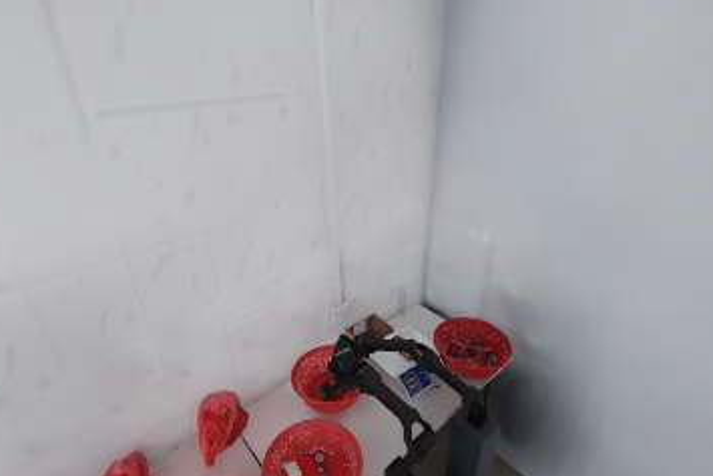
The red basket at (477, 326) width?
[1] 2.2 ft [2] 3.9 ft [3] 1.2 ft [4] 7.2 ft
3
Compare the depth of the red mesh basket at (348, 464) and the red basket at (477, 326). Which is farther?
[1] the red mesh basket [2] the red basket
2
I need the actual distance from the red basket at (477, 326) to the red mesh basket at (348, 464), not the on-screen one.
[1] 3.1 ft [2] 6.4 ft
1
